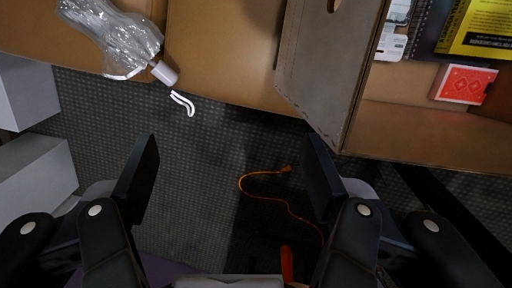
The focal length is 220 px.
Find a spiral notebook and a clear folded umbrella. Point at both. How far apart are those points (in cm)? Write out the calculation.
Spiral notebook: pixel (422, 45), depth ≈ 37.4 cm
Clear folded umbrella: pixel (116, 44), depth ≈ 41.7 cm
Offset in the image plane ≈ 54.9 cm
Depth offset = 41.7 - 37.4 = 4.3 cm
Total distance = √(offset in the image plane² + depth offset²) = √(54.9² + 4.3²) = 55.1 cm
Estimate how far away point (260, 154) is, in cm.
112.2
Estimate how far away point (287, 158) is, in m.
1.11
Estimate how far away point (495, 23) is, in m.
0.33
